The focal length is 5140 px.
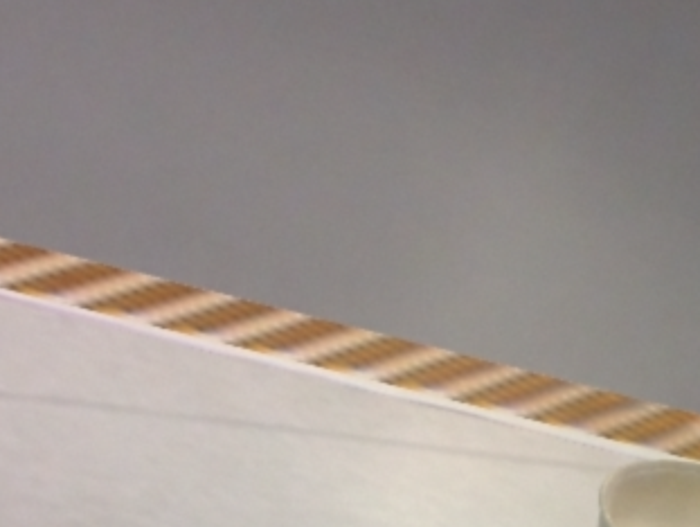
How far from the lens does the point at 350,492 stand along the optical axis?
3741mm

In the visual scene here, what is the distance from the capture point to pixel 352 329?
3.997 m

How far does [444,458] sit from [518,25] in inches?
38.30

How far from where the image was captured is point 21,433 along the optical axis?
363.0 cm

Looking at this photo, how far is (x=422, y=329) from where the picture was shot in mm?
4048

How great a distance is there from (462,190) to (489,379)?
36.3 cm

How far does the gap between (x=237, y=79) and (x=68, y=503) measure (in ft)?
2.880

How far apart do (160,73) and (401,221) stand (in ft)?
0.837

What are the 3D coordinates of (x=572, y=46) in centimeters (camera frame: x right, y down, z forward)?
(20.6, -20.1, 475.5)

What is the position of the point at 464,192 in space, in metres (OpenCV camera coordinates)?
(0.097, -0.060, 4.336)

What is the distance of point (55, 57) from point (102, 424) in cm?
64.7

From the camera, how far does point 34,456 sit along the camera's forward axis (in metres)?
3.607

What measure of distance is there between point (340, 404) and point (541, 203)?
0.558 metres

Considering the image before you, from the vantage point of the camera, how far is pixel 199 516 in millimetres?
3616

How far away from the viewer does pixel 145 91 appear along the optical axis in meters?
4.274

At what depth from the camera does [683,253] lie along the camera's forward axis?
4397 millimetres

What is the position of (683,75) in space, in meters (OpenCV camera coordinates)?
(0.312, -0.176, 4.796)

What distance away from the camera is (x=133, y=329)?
3850mm
